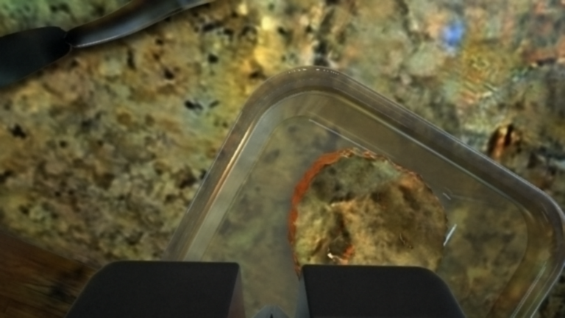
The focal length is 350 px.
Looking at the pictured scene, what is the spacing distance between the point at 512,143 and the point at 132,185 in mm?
224

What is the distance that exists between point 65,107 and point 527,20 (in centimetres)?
25.8

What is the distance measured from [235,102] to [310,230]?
0.081 m

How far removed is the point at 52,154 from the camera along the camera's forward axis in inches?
7.26

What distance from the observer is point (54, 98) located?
17.9 cm

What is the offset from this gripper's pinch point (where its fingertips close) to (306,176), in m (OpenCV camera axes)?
(0.018, -0.058, 0.038)

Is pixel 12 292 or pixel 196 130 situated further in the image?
pixel 12 292

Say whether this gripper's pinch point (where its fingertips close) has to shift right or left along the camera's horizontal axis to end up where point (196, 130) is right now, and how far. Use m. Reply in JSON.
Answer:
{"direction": "left", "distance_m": 0.042}

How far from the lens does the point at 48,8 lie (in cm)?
17.2

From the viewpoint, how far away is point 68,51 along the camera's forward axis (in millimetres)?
172

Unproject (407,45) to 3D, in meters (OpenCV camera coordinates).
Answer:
(0.069, -0.063, 0.192)

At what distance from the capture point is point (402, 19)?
18.9cm

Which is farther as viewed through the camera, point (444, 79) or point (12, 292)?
point (12, 292)

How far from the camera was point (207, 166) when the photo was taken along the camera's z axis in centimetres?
19.3

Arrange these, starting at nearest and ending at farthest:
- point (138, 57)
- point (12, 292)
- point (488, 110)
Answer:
point (138, 57), point (488, 110), point (12, 292)

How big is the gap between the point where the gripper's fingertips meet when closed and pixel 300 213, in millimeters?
52

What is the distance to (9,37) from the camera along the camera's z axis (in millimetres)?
169

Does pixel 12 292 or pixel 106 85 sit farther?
pixel 12 292

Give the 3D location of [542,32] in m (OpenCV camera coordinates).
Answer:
(0.149, -0.073, 0.198)

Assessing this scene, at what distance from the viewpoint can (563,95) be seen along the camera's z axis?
0.675ft

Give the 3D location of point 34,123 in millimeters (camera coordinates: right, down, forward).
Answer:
(-129, -19, 181)

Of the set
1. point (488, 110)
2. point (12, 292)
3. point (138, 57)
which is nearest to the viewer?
point (138, 57)

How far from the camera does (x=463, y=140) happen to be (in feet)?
0.673

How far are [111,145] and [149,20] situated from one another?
68mm

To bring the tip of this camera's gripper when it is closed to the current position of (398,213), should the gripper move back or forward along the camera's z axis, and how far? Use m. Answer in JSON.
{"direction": "forward", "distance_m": 0.039}

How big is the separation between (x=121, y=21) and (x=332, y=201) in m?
0.140

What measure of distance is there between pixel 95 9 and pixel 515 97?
23.6 cm
